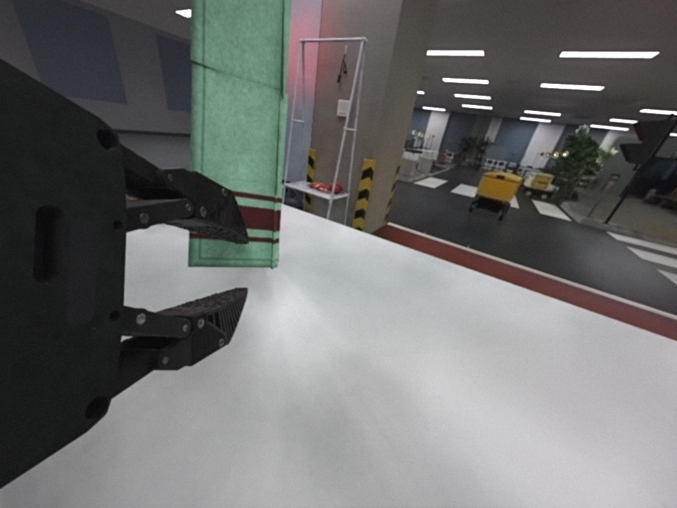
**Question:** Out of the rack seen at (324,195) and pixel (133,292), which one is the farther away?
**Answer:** the rack seen at (324,195)

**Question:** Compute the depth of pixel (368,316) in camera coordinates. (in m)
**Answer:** 0.325 metres

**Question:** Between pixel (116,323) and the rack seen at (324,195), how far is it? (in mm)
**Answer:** 2097 millimetres

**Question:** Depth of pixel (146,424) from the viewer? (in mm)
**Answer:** 185 millimetres

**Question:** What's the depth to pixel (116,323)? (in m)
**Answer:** 0.065 metres

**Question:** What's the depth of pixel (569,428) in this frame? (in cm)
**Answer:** 22.6 centimetres

